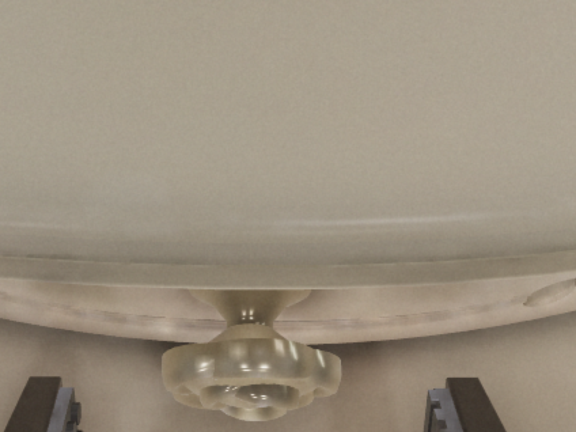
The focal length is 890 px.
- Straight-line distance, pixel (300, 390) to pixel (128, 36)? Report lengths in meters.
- Close to 0.061 meters.
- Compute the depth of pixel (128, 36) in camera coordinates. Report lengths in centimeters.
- 10.2 centimeters or so.
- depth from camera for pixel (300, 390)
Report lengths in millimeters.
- About 134 millimeters from the camera.
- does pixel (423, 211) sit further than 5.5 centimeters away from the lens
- yes
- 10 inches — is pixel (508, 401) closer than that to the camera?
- yes
